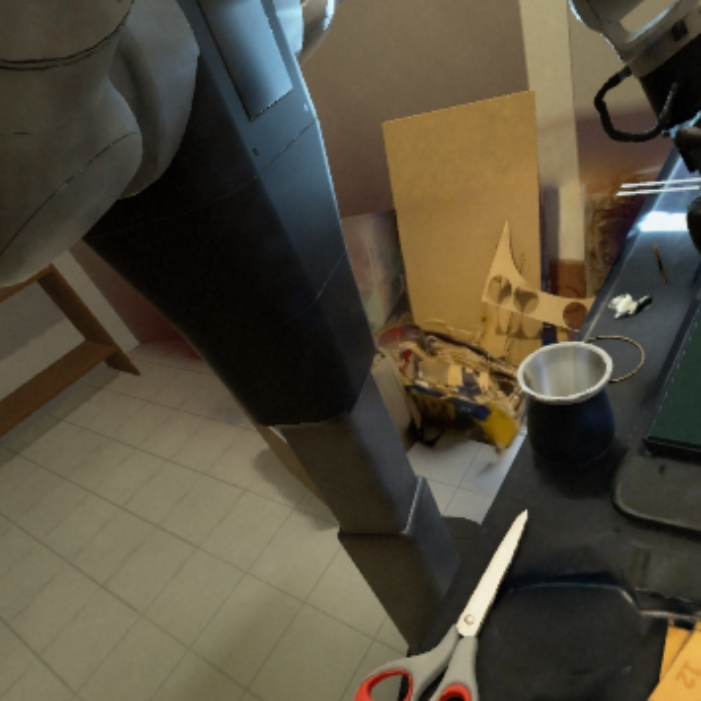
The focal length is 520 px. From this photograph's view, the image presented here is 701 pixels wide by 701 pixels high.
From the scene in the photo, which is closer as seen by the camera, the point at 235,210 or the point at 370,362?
the point at 235,210

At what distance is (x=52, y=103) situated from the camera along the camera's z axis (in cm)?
19.6

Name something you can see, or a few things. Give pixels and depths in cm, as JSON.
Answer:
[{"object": "black cup", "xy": [583, 401], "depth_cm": 43.1}, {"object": "grey red scissors", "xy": [468, 621], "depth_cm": 38.0}]

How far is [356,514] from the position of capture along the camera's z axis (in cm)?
66.9

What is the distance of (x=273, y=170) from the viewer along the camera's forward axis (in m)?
0.433

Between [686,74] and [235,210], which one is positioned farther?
[686,74]

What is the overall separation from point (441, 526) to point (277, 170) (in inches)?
22.41

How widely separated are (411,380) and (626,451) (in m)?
1.233

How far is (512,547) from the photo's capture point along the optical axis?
422mm

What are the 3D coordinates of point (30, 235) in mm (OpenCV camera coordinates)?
(-138, -44, 258)

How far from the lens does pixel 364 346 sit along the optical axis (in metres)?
0.578

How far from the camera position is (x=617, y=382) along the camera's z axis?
550 millimetres

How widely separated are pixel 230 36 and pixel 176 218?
0.409 feet

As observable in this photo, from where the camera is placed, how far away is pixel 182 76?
1.180 ft

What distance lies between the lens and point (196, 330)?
0.493 metres

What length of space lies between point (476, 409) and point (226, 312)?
1.224 metres

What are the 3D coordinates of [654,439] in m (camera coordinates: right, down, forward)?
(0.276, 0.084, 0.433)
